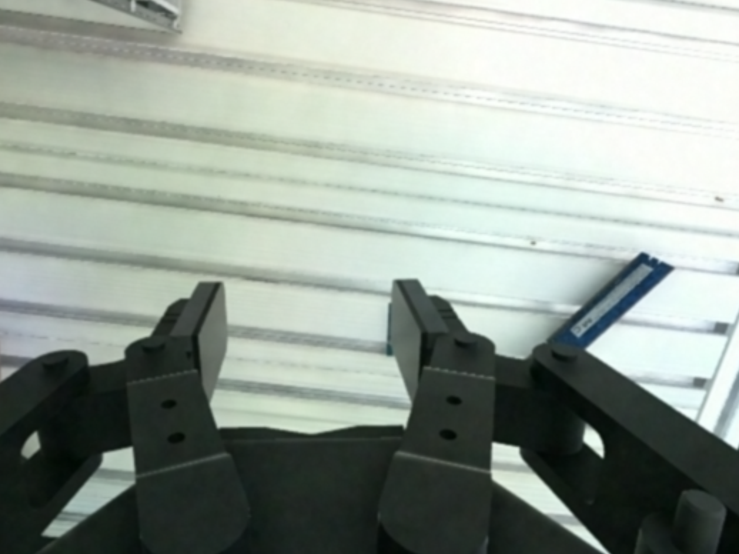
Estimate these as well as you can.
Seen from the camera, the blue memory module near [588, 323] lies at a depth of 33.9 centimeters.
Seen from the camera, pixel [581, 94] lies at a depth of 30.9 centimeters.
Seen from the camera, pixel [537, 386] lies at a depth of 11.2 centimeters.
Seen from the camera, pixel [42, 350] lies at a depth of 32.2 centimeters.
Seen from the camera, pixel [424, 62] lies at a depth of 29.1 centimeters.
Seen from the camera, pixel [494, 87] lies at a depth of 30.1 centimeters.
